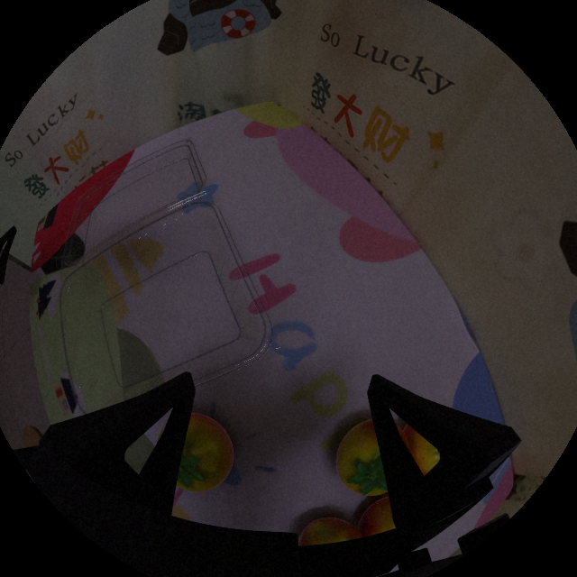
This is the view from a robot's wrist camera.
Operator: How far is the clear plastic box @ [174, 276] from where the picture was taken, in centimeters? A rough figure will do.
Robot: The clear plastic box @ [174, 276] sits about 22 cm away.
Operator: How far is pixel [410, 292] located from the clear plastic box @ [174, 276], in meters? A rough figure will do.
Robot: Straight line: 0.27 m.
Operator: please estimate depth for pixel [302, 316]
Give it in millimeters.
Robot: Its depth is about 219 mm.
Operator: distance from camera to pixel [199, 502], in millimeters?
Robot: Approximately 144 mm.
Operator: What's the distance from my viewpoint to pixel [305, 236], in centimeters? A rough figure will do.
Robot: Approximately 25 cm.
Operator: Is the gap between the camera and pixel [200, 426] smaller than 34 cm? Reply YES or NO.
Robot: YES
